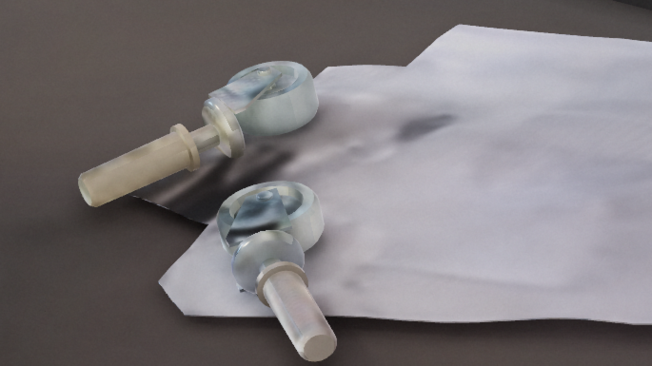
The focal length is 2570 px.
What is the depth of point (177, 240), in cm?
103.0
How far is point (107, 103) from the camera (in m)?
1.160
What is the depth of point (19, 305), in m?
1.000
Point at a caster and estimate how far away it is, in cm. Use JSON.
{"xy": [281, 93], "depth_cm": 107.5}
